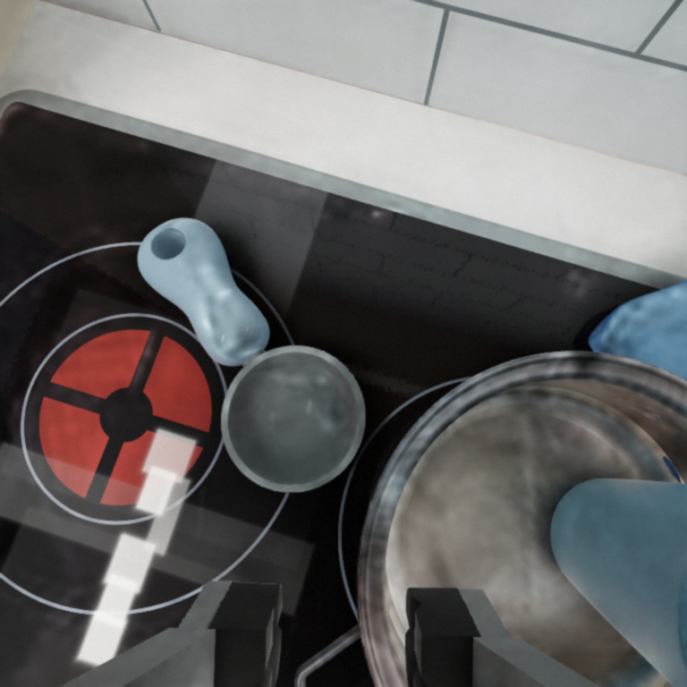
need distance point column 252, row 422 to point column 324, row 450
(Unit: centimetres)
About 2.1 centimetres.
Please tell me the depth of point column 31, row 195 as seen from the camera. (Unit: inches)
About 5.3 inches.
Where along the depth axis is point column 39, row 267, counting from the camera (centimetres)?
About 13.1 centimetres.
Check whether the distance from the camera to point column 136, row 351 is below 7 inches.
Yes.
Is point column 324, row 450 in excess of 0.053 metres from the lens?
Yes.
